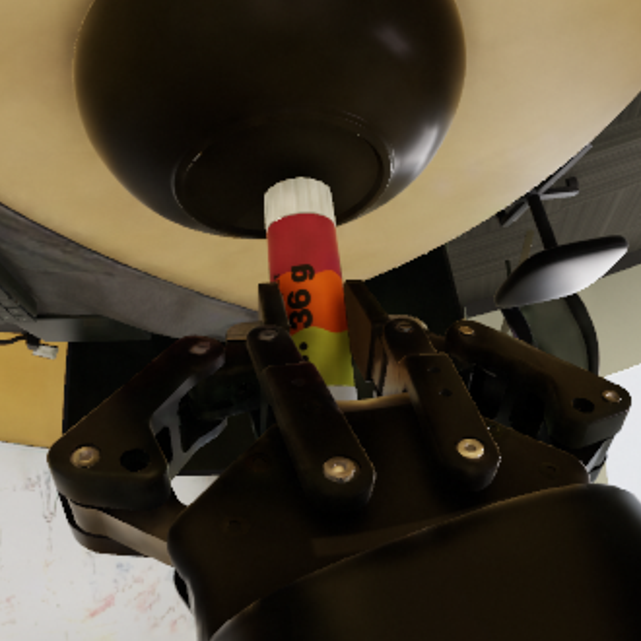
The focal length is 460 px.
Operator: From where this photo was taken, how far away is the spot at pixel (570, 249)?
[A] 13.2 inches [B] 6.8 inches [C] 25.9 inches [D] 50.6 inches
Robot: D
Operator: Give me the depth of the bowl seen at (350, 61).
[A] 5.5 inches [B] 11.3 inches [C] 23.2 inches [D] 47.7 inches
Robot: A
Operator: Who's farther from the camera here, the spot at pixel (480, 422) or the spot at pixel (247, 303)?
[A] the spot at pixel (480, 422) [B] the spot at pixel (247, 303)
Robot: B
